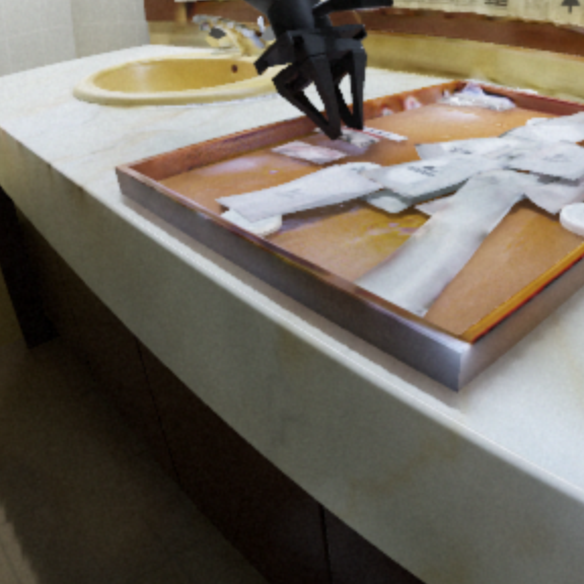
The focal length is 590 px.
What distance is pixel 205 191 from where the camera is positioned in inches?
18.13

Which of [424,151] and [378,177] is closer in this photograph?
[378,177]

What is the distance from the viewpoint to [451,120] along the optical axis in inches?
23.81

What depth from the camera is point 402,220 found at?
38.7cm

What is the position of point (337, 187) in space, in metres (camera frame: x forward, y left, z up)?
(0.422, -0.033, 0.076)

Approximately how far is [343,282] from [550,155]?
0.895 feet

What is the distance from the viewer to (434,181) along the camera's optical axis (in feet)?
1.352

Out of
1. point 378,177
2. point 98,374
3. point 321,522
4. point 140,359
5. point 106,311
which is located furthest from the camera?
point 98,374

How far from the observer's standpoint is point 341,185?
1.393 feet

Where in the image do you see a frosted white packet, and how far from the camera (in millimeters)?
[290,197], 407 millimeters

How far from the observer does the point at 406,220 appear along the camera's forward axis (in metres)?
0.386

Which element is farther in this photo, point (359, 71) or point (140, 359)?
point (140, 359)

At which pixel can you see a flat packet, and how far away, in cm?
(453, 169), 43.0 cm

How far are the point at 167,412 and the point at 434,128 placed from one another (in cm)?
61.4

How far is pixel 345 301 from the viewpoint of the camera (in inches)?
10.85

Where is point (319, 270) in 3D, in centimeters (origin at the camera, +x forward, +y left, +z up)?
(29.2, -1.4, 1.1)

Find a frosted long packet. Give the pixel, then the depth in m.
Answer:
(428, 266), 0.319 m

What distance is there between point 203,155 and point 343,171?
140 millimetres

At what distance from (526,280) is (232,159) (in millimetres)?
313

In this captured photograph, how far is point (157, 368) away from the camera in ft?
2.843
